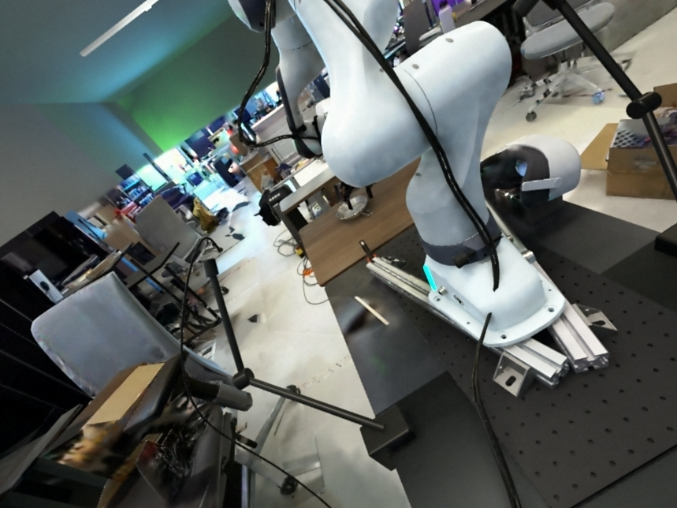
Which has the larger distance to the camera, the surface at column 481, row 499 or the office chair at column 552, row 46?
The office chair at column 552, row 46.
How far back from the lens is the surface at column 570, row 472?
34.1 cm.
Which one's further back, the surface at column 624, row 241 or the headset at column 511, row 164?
The headset at column 511, row 164.
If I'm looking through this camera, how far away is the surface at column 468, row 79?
32.7 cm.
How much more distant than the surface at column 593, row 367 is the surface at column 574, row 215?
20.7 cm.
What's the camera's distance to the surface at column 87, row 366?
102.3 cm.
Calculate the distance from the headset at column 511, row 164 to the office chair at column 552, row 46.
192.9 cm.
